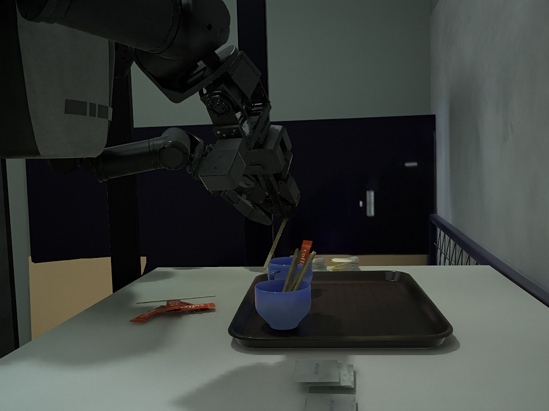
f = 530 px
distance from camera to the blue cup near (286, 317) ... 0.760 m.
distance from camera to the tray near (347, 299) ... 0.938 m.
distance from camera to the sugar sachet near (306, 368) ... 0.591 m.
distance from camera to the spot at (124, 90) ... 1.998 m.
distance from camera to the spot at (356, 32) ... 2.465 m.
